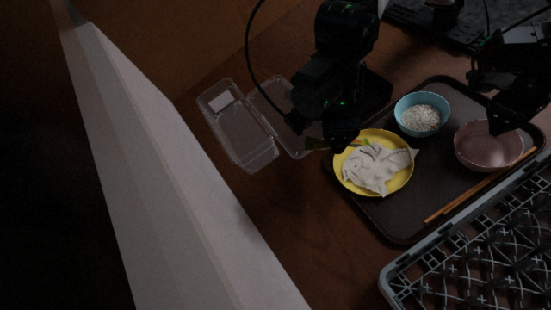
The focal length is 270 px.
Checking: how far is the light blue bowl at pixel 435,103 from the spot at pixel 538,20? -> Approximately 1579 mm.
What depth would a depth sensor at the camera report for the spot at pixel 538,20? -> Approximately 1574 mm.
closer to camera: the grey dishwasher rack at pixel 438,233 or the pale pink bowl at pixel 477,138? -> The grey dishwasher rack.
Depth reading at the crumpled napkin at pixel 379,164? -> Approximately 660 mm.
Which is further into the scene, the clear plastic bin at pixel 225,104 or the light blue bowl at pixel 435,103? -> The clear plastic bin.
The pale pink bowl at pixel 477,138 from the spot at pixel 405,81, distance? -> Approximately 243 mm.
